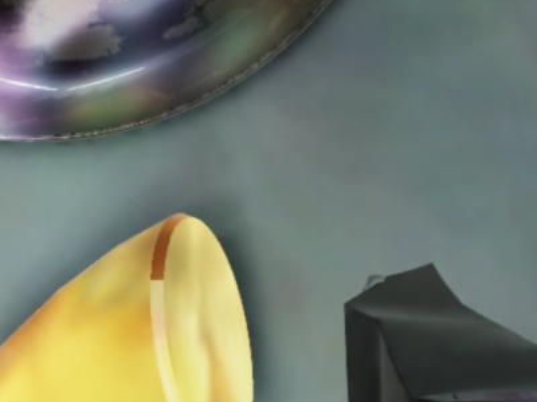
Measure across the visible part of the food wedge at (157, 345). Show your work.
Physical size ~ 3.8 cm
Endpoints: (1, 345), (249, 345)
Apparent size = 249 - 1 = 248 px
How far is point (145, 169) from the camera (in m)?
0.197
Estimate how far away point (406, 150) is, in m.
0.195
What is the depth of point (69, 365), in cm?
17.0
